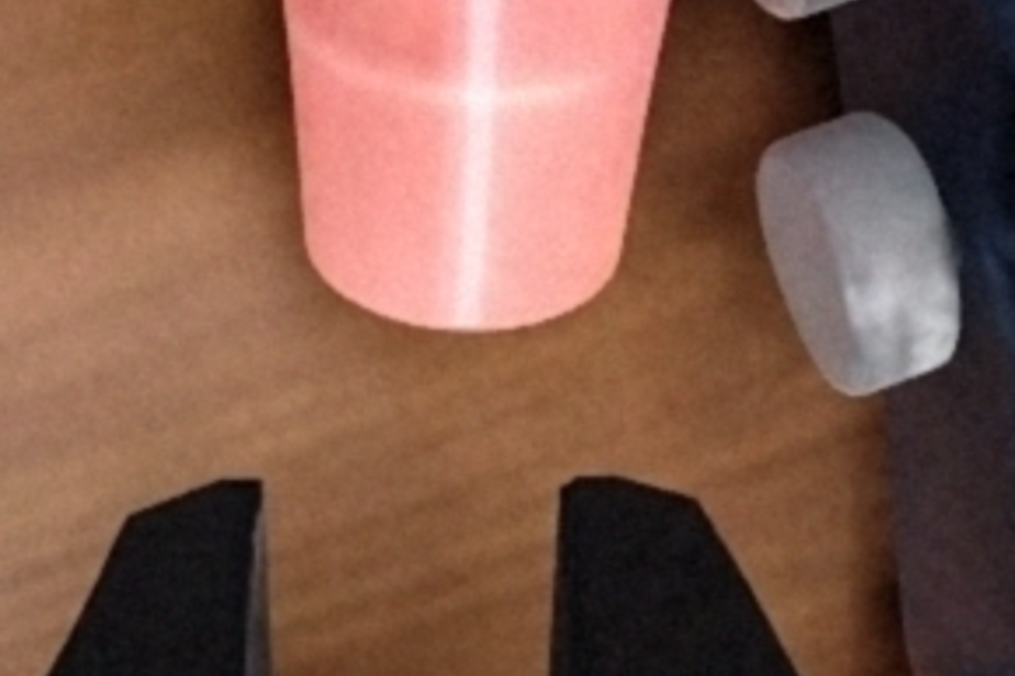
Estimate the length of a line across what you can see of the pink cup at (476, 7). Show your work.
Actual span: about 3.5 cm
Endpoints: (284, 7), (668, 7)
Span in the image = 668 - 284 = 384 px
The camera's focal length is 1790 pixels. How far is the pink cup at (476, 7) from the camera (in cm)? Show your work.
Distance from the camera = focal length * actual span / span in the image = 1790 * 3.5 / 384 = 16.3 cm
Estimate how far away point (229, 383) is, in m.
0.208
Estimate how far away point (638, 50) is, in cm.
16.1
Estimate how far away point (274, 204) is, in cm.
19.8
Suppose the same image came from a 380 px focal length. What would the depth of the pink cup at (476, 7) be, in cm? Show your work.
Distance from the camera = focal length * actual span / span in the image = 380 * 3.5 / 384 = 3.5 cm
